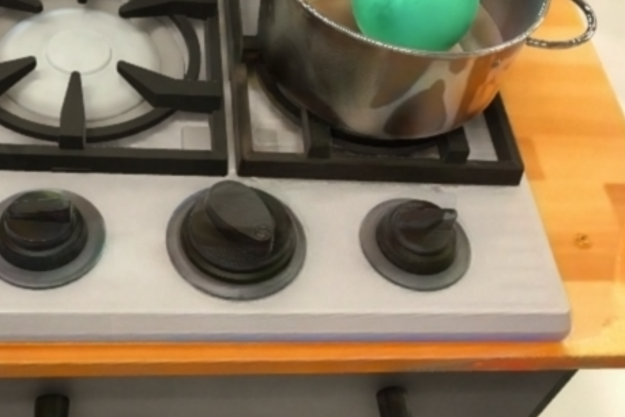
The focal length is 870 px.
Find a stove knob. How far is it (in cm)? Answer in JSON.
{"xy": [410, 228], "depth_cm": 37.1}
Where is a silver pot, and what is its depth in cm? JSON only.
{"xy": [320, 8], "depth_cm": 44.5}
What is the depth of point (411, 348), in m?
0.372
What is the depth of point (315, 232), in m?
0.384
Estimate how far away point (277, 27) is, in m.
0.379
